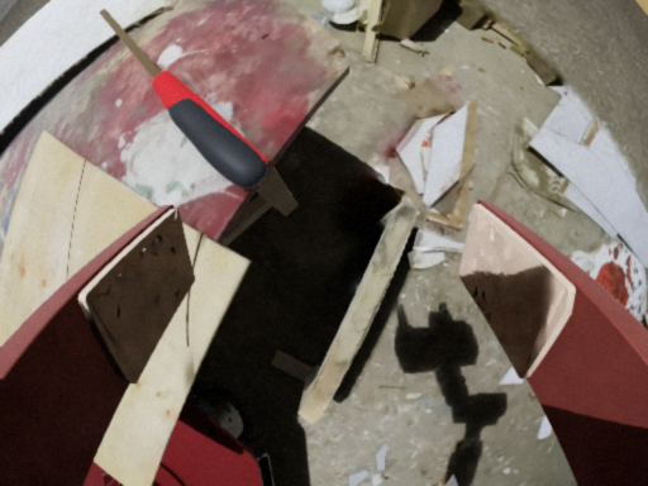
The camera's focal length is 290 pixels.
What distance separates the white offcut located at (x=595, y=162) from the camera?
63.1 cm.
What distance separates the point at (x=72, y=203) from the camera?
20.6 cm.
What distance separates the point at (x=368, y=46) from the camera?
65.1 cm.
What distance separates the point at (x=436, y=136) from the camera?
63.0 cm.
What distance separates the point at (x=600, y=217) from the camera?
63.1 cm.
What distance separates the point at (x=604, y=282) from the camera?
62.6 cm.
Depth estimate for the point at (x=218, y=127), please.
19.0 cm.
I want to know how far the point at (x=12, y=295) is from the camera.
20.5 cm.
